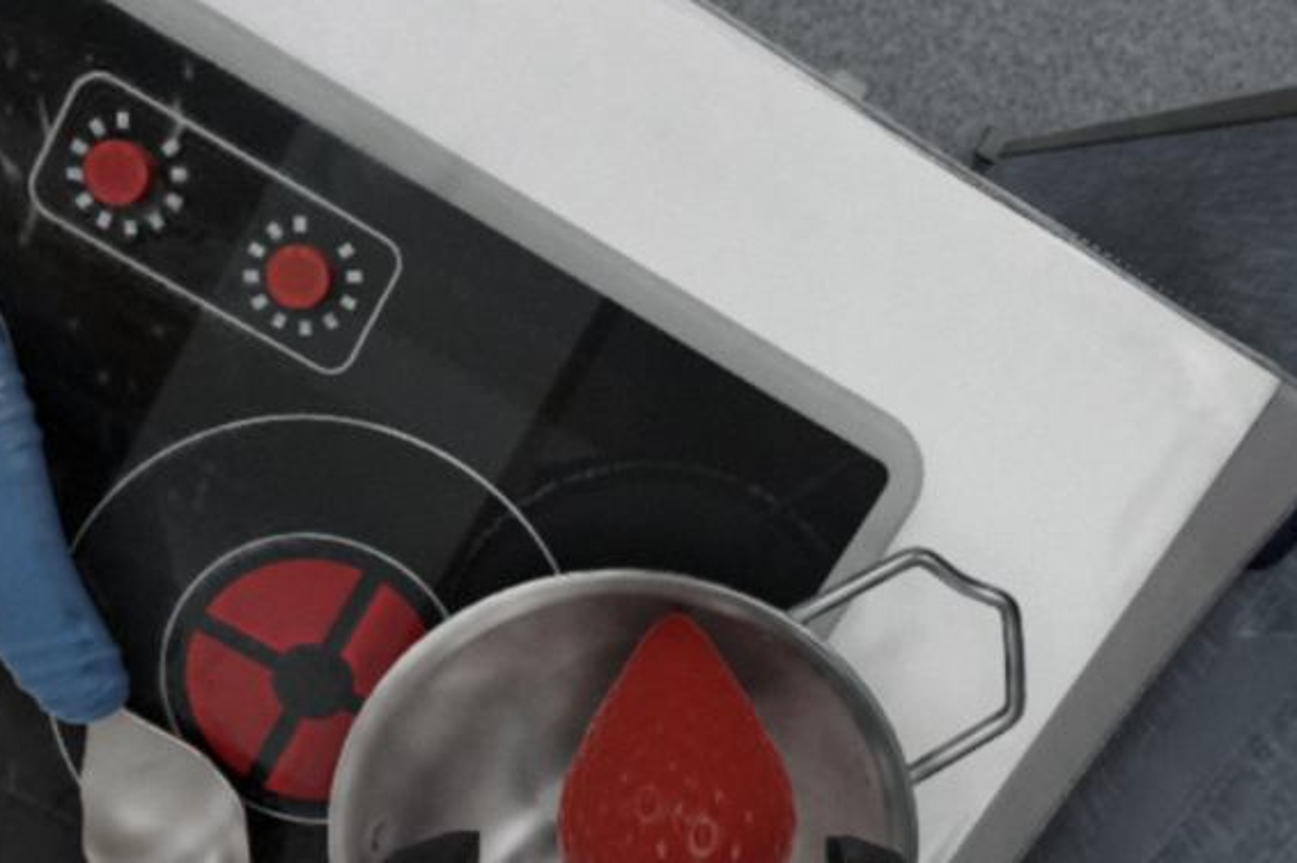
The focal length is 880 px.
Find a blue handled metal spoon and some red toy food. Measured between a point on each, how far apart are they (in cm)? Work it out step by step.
Blue handled metal spoon: at (8, 535), depth ≈ 15.4 cm
Red toy food: at (657, 841), depth ≈ 13.4 cm
Gap in the image plane ≈ 12.2 cm
Depth gap = 15.4 − 13.4 = 2.0 cm
Distance = √(gap in the image plane² + depth gap²) = √(12.2² + 2.0²) = 12.4 cm
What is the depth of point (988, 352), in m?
0.170
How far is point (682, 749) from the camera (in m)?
0.142
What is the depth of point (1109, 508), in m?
0.174
